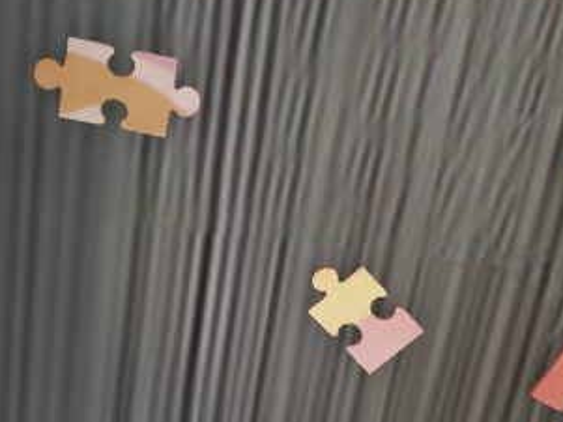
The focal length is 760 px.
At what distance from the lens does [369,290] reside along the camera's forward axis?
16.2 cm

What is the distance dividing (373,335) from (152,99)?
6.8 centimetres

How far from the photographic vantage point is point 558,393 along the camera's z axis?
170 millimetres

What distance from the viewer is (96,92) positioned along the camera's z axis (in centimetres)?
14.7

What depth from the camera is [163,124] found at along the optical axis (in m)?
0.149

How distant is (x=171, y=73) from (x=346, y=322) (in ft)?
0.209

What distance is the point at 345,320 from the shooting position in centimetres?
16.4

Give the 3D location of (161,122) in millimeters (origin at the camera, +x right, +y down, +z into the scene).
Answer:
(-23, -17, 149)

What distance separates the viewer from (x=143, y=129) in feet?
0.490

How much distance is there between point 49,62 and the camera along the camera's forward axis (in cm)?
14.5

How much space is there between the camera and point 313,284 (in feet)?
0.528

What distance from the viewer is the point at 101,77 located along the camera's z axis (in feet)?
0.479

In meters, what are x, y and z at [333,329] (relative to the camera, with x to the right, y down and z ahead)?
(0.011, 0.025, 0.164)

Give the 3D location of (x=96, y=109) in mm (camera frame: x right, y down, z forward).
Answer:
(-36, -20, 148)
